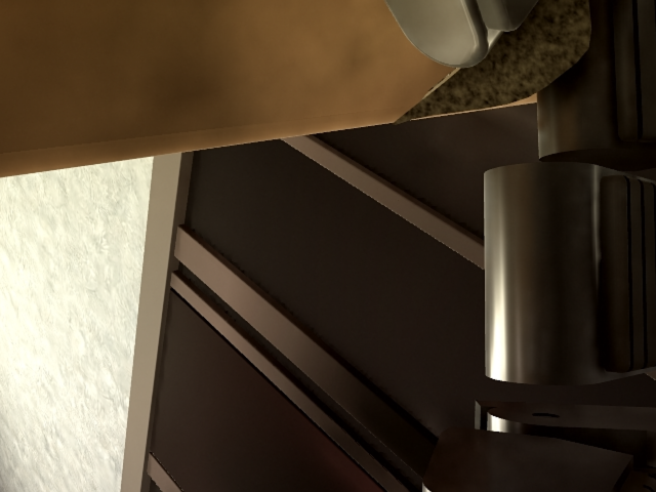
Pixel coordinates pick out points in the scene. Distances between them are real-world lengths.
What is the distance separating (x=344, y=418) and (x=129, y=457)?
566mm

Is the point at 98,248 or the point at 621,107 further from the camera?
the point at 98,248

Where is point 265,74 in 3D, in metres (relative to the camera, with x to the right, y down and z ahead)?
(-0.011, -0.032, 0.123)

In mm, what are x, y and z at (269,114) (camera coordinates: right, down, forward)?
(-11, -26, 129)

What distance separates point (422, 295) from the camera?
0.628 metres

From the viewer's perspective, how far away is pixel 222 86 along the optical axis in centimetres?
11.7

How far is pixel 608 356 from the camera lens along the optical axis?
6.7cm

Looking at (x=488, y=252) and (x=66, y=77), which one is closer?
(x=488, y=252)

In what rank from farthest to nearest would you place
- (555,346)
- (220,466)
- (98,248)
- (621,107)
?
(98,248) > (220,466) > (621,107) > (555,346)

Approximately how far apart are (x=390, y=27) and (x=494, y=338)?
0.296 feet

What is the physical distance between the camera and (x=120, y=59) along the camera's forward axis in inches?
3.98

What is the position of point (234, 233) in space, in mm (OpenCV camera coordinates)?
(-116, -16, 821)

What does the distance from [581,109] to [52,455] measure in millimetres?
1595

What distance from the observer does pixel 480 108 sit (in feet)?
0.303

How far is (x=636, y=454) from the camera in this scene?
0.212 ft

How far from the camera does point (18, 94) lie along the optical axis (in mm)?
93

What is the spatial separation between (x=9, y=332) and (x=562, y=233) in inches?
63.32

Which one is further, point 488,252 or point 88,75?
point 88,75

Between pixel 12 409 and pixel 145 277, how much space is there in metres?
0.864

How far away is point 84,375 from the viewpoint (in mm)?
1243

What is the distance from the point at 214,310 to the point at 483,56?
818 mm

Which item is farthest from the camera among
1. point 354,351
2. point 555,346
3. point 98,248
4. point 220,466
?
point 98,248

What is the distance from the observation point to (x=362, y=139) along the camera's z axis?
63.8 cm
